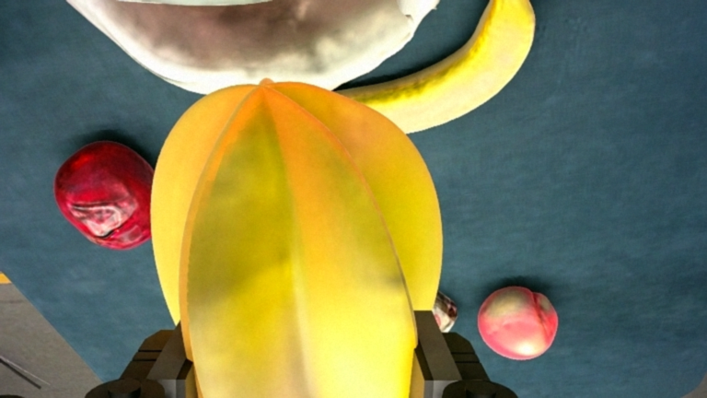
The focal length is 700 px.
Seen from the wrist camera, the dark red fruit at (x=89, y=186) is offset from the fingertips by 6.6 inches left.
The dark red fruit at (x=89, y=186) sits 19.7 inches from the camera.
